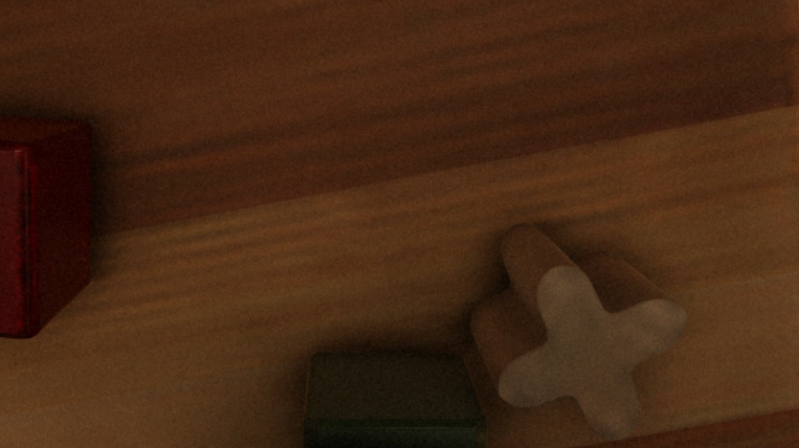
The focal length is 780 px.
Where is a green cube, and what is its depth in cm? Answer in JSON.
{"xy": [427, 396], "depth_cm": 13.1}
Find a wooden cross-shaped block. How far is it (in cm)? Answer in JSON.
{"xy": [545, 328], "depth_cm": 12.0}
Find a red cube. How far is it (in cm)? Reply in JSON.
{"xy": [19, 237], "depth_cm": 11.4}
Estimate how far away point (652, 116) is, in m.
0.140
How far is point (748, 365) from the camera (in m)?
0.152
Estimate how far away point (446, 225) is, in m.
0.144
